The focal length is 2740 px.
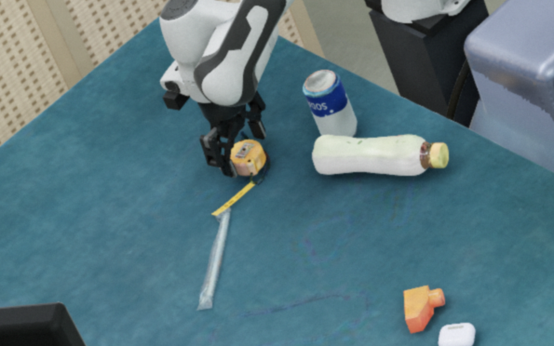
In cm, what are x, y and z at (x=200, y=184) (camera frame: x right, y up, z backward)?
(-12.6, -1.9, -450.8)

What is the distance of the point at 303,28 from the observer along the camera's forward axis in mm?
5522

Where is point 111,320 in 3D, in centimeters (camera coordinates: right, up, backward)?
(-26.3, -23.4, -433.3)

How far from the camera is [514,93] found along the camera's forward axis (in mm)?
4498

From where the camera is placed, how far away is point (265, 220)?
14.406 feet

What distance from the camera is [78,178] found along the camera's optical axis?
4622 mm

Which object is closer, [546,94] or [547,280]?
[547,280]

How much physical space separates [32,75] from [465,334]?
139.9cm

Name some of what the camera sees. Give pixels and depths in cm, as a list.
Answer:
- yellow tape measure (242, 158): 447.2 cm
- orange angular block (425, 299): 410.0 cm
- white bottle (337, 153): 437.2 cm
- clear wrapped straw (217, 252): 435.4 cm
- white earbud case (456, 334): 403.8 cm
- blue white can (330, 93): 440.1 cm

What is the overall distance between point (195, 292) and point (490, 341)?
529 millimetres

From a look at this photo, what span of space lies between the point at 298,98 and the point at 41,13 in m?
0.719

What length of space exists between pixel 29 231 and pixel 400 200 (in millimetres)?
655

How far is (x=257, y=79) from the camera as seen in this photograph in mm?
4226

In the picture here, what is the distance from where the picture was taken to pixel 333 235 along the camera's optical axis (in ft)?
14.153

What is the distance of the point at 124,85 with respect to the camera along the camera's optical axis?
15.651ft

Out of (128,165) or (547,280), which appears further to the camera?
(128,165)

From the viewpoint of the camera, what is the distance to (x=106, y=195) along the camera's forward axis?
179.68 inches
